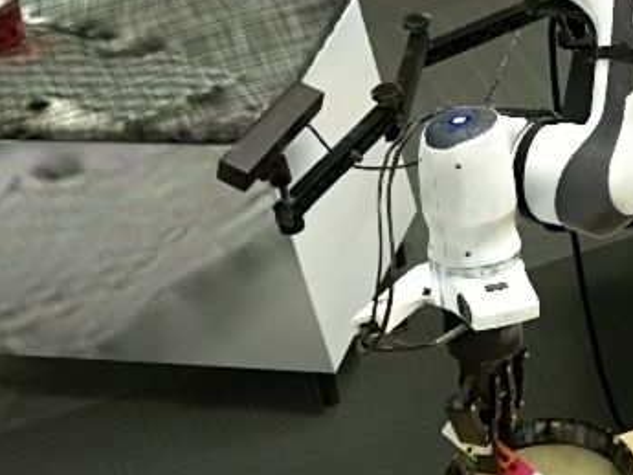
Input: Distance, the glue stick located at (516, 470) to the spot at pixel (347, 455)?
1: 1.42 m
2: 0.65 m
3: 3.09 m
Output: 1: 1.42 m
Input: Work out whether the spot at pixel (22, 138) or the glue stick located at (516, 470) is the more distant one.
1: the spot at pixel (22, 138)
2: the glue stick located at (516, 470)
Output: 1: the spot at pixel (22, 138)
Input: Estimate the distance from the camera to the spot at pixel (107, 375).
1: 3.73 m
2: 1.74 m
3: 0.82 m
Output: 1: 3.73 m
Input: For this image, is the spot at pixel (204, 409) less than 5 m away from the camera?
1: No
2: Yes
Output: 2: Yes
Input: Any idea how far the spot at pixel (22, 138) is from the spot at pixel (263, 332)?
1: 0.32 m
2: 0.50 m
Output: 2: 0.50 m
